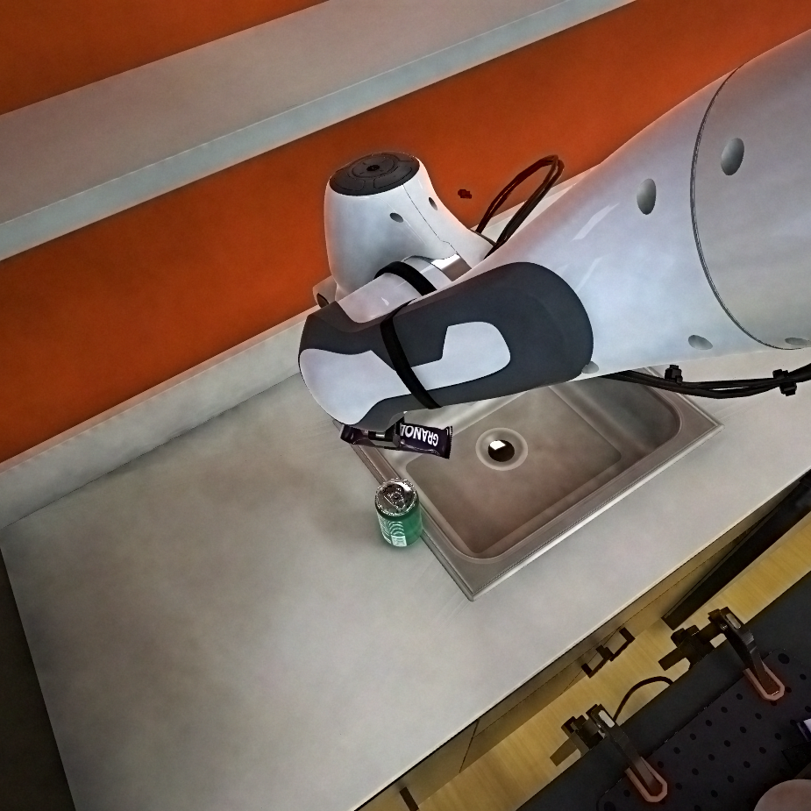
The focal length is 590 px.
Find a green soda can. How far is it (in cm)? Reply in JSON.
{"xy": [394, 494], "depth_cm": 76.0}
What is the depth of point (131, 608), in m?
0.81
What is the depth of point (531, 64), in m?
0.87
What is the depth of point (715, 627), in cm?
73.8
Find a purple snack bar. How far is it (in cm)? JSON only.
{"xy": [439, 441], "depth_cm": 72.2}
